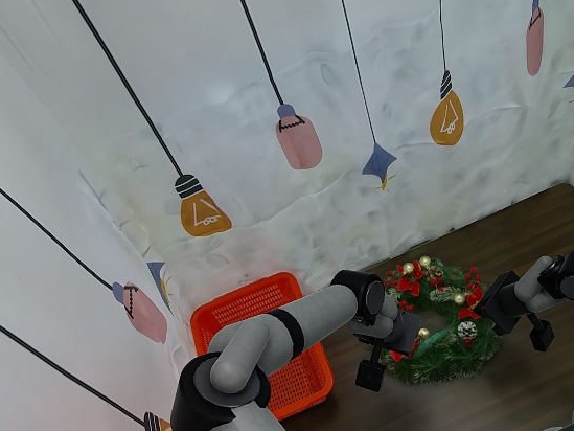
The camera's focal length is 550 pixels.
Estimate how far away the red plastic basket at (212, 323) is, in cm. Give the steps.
Actual size ≈ 26.0 cm
Edges: (193, 335), (294, 276)
Size in pixels = sqrt((294 - 193)^2 + (335 - 276)^2) = 117 px
Depth = focal length * actual size / size in pixels = 550 * 26.0 / 117 = 122.2 cm
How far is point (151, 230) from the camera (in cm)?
104.1
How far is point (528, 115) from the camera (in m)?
1.147
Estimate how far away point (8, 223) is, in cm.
59.4
